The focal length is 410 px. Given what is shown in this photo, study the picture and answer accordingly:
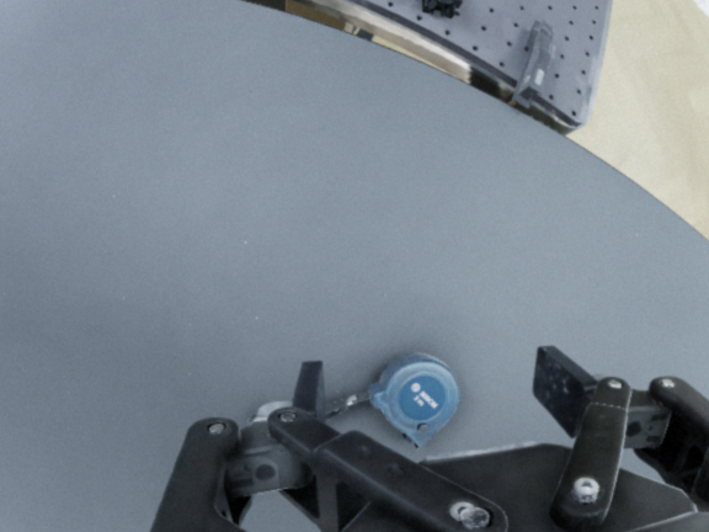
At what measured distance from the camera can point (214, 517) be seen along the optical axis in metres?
0.065

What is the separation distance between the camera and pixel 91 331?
0.941 ft

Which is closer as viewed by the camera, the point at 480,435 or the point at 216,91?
the point at 216,91

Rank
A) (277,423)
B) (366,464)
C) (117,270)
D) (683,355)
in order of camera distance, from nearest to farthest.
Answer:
(366,464) → (277,423) → (117,270) → (683,355)

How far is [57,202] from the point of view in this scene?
285 mm

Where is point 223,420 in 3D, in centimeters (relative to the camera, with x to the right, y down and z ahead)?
(-3.5, 4.2, 10.1)

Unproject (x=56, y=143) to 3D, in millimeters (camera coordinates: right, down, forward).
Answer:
(-266, -111, 286)

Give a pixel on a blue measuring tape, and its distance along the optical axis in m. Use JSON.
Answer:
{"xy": [420, 404], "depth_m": 0.288}

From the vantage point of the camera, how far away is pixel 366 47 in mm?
328

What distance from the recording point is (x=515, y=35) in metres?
0.348

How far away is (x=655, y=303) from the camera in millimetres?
364

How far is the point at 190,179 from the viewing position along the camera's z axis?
0.303 meters

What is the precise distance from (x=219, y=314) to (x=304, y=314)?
0.066 meters

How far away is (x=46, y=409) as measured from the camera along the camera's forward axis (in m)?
0.276

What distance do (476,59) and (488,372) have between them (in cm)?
28.8

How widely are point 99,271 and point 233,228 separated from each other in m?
0.121

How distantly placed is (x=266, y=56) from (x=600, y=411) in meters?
0.345

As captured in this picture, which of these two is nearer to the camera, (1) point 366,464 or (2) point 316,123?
(1) point 366,464
